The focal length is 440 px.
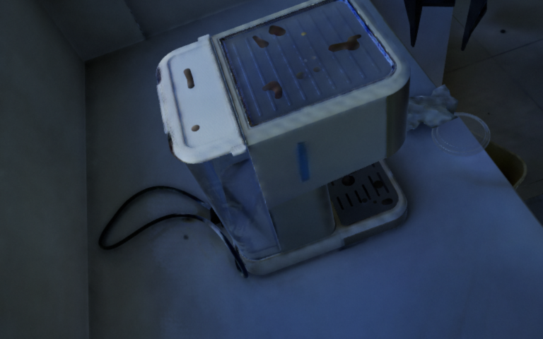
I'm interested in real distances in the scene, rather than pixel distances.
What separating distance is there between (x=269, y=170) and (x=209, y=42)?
0.578 feet

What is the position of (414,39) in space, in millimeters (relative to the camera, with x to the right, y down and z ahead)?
(236, -215, 717)

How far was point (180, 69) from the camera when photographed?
498 mm

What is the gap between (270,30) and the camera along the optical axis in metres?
0.505

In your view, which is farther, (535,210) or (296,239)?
(535,210)

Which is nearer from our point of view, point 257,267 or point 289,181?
point 289,181

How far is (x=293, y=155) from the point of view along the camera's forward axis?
1.468 feet

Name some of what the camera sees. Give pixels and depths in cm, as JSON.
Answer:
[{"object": "coffee machine", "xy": [309, 117], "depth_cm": 41.6}, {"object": "clear plastic lid", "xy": [473, 129], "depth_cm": 69.6}, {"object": "drip tray", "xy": [349, 218], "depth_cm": 61.8}]

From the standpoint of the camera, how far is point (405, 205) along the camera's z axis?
61.7 cm

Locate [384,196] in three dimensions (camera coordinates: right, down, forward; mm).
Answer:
(162, 39, 625)

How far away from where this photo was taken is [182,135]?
1.430 ft

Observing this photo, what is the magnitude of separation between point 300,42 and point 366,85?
103mm

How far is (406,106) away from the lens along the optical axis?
1.487 feet

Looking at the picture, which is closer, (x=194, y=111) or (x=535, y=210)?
(x=194, y=111)

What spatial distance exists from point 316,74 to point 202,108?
0.404 ft

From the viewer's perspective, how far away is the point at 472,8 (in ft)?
2.147

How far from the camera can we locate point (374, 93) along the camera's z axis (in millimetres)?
416

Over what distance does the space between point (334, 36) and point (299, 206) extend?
0.200 m
